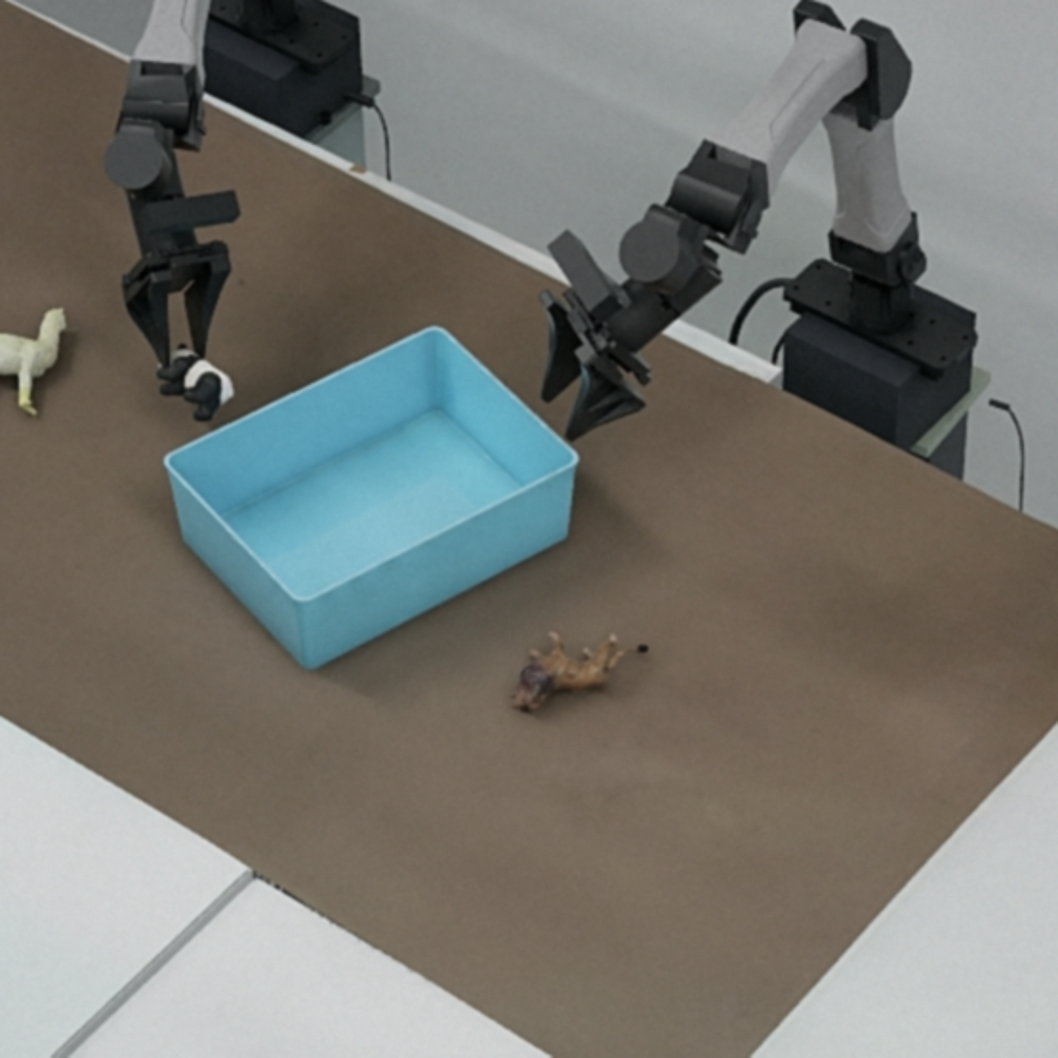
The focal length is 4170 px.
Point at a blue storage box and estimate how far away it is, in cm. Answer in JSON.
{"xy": [416, 483], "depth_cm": 405.8}
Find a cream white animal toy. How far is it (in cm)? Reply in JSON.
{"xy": [16, 349], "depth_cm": 414.9}
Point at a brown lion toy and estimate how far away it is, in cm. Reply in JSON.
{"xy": [601, 662], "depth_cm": 384.4}
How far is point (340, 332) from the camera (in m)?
4.225
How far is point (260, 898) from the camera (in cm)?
368.5
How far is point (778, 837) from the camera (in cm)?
372.8
